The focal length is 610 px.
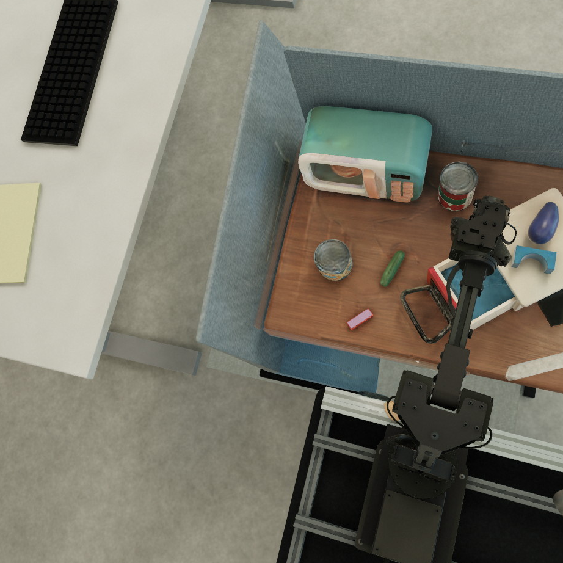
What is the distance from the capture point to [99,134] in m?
1.263

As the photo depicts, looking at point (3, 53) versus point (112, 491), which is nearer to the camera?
point (3, 53)

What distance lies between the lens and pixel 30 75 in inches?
52.60

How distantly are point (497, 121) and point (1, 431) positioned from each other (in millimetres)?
1684

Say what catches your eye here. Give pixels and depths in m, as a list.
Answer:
- short can [333, 257]: 1.101 m
- drawer [440, 294]: 1.038 m
- keyboard [86, 49]: 1.301 m
- blue arch block [548, 265]: 0.949 m

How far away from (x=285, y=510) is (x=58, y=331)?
2.839 feet

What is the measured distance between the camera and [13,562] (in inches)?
71.48

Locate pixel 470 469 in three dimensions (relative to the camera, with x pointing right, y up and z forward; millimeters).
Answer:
(318, -316, 1056)

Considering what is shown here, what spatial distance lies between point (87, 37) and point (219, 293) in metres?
0.682

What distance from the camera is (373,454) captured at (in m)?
1.059

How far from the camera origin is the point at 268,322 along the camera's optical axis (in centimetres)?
114.9

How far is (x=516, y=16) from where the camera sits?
1.933 meters

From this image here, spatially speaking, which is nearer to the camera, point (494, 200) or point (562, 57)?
point (494, 200)

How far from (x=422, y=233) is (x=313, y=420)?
1.297 feet

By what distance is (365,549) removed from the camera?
3.288 ft

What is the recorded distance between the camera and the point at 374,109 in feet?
3.515

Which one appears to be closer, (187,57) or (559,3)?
(187,57)

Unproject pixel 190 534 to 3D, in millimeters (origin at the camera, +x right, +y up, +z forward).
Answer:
(-249, -693, 1740)
